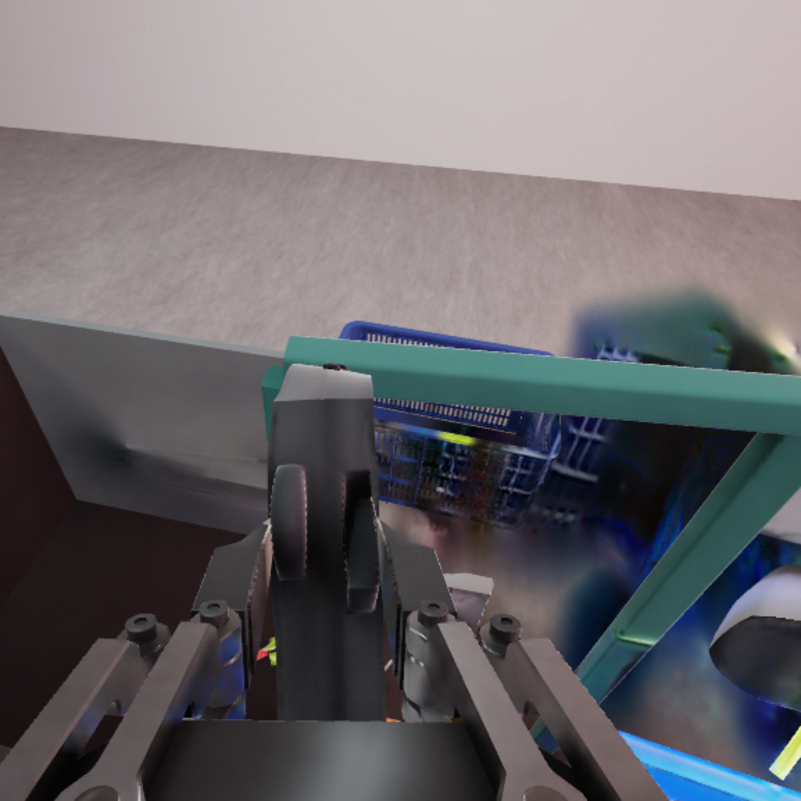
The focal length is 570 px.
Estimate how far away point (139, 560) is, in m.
1.18
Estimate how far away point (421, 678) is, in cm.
10.9
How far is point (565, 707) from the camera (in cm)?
8.0
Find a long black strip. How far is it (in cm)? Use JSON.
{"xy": [310, 574], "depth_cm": 16.8}
